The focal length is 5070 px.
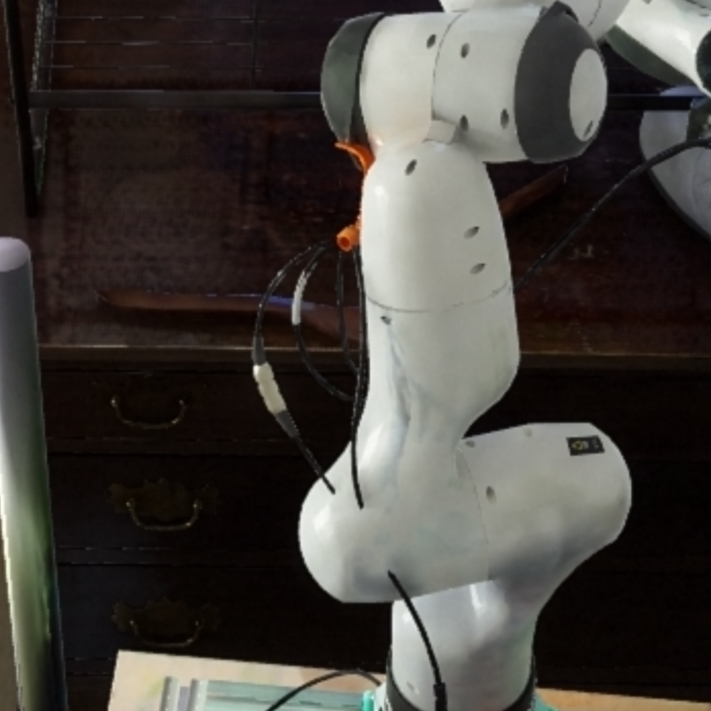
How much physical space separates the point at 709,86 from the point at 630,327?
0.400 metres

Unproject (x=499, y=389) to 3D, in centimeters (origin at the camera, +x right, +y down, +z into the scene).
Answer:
(10.7, 2.5, 378.9)

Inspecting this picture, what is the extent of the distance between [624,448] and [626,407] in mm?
57

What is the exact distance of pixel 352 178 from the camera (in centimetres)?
454.8

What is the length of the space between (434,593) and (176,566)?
2.541 feet

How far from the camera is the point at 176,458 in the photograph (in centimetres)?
456.1

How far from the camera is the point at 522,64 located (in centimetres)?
373.8

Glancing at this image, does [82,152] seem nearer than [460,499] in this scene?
No

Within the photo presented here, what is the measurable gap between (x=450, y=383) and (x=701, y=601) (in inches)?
38.65

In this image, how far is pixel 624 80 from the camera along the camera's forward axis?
462.2 centimetres

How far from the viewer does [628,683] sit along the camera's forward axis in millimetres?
4799

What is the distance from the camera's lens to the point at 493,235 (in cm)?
375.2

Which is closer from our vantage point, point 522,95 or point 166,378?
point 522,95

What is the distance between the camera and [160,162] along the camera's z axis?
456.5 cm

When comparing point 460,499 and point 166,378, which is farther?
point 166,378

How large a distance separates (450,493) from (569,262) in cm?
70.1

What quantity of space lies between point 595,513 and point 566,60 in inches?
13.96

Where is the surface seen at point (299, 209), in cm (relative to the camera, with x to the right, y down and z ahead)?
(-5.0, -13.0, 452.5)

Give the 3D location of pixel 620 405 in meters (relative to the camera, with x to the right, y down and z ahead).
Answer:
(0.234, 0.044, 4.486)

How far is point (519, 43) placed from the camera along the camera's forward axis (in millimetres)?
3752

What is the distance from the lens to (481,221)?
374.0cm
